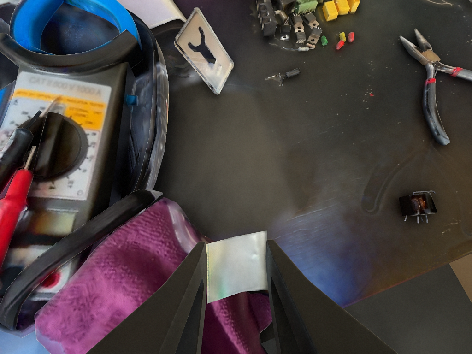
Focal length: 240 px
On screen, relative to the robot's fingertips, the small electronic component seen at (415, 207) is higher.
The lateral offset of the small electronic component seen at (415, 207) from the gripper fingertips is 6 in to the right.
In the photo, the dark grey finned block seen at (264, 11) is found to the right of the gripper.
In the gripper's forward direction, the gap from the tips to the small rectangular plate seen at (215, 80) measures 7 in.
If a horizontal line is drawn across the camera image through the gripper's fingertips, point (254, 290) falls below it.
